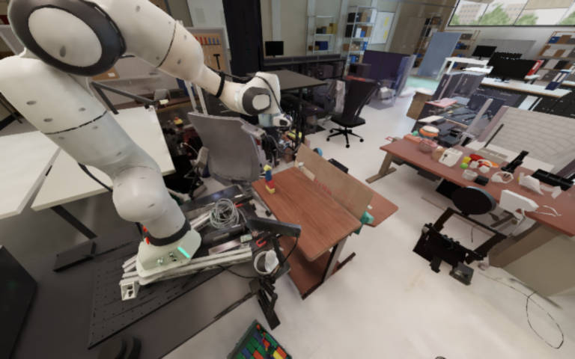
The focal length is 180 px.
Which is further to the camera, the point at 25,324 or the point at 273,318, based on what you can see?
the point at 273,318

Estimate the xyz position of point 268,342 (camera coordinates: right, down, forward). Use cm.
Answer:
(-11.4, 98.0, 107.9)

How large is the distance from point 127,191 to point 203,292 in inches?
18.01

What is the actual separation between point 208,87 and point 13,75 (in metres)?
0.366

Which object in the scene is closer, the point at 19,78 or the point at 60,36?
the point at 60,36

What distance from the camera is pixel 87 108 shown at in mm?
347

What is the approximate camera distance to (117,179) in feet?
1.491

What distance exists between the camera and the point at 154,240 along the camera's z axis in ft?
1.958

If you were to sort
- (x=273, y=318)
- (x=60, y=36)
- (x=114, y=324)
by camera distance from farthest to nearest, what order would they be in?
1. (x=273, y=318)
2. (x=114, y=324)
3. (x=60, y=36)

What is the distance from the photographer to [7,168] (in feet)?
4.138

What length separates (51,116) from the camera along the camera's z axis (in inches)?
12.47

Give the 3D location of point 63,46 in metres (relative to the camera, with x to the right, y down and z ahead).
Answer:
(-0.322, -0.191, 0.259)

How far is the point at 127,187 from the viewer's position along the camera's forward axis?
42.4 centimetres

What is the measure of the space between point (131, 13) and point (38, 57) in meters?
0.160

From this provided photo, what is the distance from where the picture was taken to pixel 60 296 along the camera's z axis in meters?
0.640

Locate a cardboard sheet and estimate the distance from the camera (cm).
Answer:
[331,179], 106.6 cm

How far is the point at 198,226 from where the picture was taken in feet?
2.695

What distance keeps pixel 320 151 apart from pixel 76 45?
8.165 ft
